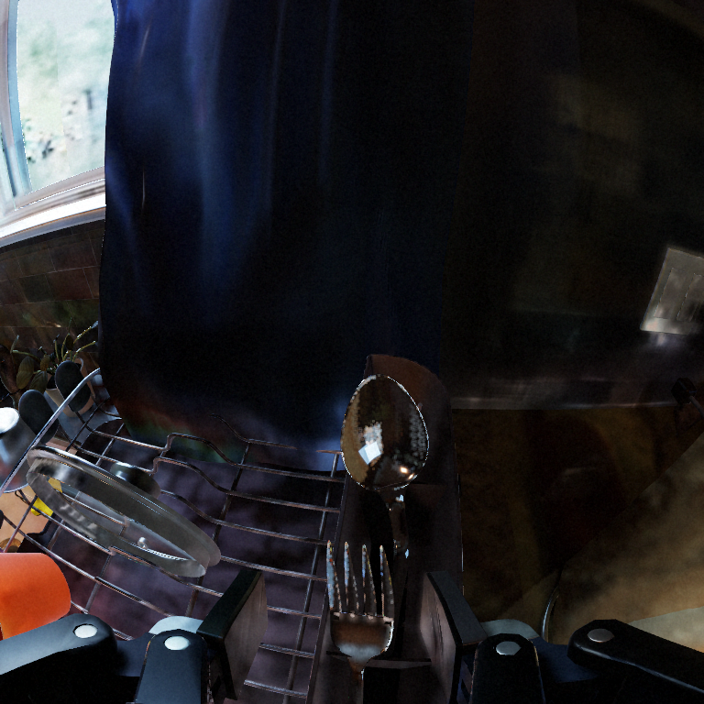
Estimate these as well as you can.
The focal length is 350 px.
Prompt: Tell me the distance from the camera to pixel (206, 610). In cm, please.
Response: 22.2 centimetres

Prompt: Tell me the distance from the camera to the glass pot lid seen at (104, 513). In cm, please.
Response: 21.3 centimetres

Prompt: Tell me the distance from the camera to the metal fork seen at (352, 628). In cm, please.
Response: 11.6 centimetres

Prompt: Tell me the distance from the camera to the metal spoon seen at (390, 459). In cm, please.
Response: 18.8 centimetres

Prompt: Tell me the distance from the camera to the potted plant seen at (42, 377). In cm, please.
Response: 34.6 centimetres

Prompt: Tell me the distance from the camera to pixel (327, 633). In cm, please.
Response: 11.6 centimetres

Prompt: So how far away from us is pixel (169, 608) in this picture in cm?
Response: 21.8 centimetres

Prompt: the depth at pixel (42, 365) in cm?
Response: 33.4 centimetres

